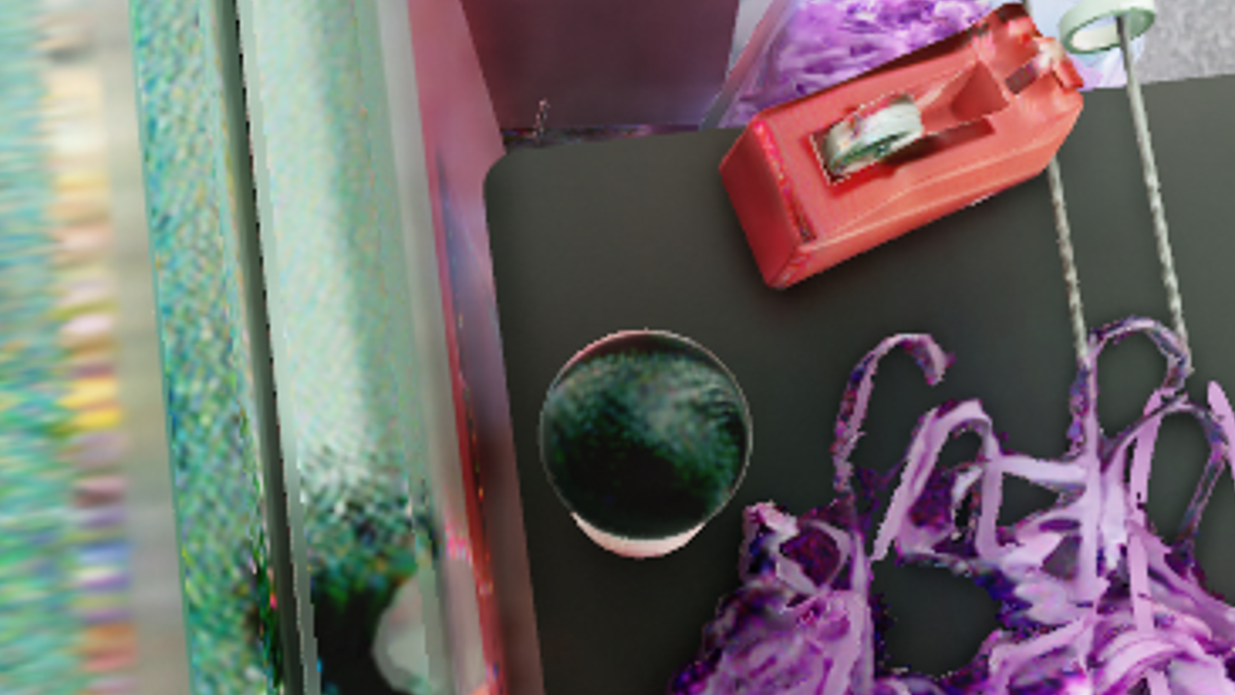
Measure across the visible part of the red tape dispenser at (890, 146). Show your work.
Actual span ≈ 15.6 cm
Endpoints: (736, 215), (1075, 65)
Span in the image = √((1075 - 736)² + (215 - 65)²) = 371 px
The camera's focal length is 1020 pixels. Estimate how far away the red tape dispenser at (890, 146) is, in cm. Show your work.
Depth = focal length × actual span / span in the image = 1020 × 15.6 / 371 = 42.9 cm
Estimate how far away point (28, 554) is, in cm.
29.5
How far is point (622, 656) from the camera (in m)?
0.458
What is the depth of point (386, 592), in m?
0.290
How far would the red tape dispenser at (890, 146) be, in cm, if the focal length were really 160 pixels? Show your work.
Depth = focal length × actual span / span in the image = 160 × 15.6 / 371 = 6.7 cm
